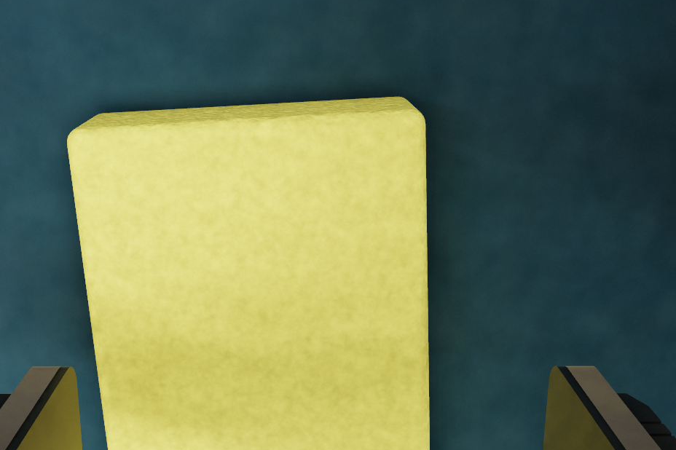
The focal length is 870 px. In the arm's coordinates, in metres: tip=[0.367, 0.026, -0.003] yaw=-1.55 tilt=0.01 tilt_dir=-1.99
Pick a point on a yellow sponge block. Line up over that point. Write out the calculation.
Yellow sponge block: pixel (321, 291)
Spot straight below the gripper: (310, 361)
Gap right in the image ≈ 0.002 m
Gap up in the image ≈ 0.016 m
Image right, in the arm's axes = (cos(yaw), sin(yaw)) = (cos(-1.55), sin(-1.55)) = (0.021, -1.000)
Image up, in the arm's axes = (-sin(yaw), cos(yaw)) = (1.000, 0.021)
Move = gap right * image right + gap up * image up = 0.002 * (0.021, -1.000) + 0.016 * (1.000, 0.021) = (0.016, -0.002) m
New position = tip + move = (0.367, 0.026) + (0.016, -0.002) = (0.383, 0.024) m
Length of the move = sqrt(0.016^2 + (-0.002)^2) = 0.016 m
Lined up to begin with (within 0.02 m)? 0.016 < 0.02, so yes
